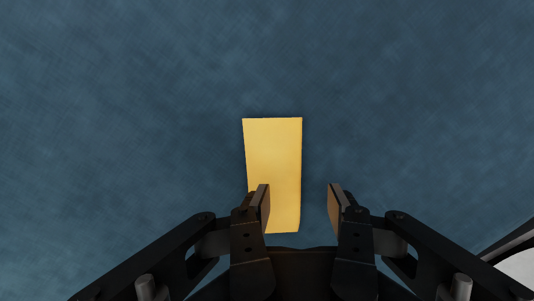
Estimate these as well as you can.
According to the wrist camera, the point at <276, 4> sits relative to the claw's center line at 12.5 centimeters up.
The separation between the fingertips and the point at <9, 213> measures 23.7 centimeters.
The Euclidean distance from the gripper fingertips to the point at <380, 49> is 11.7 centimeters.
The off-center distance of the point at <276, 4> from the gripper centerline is 1.4 centimeters to the left.
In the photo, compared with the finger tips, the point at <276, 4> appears higher.
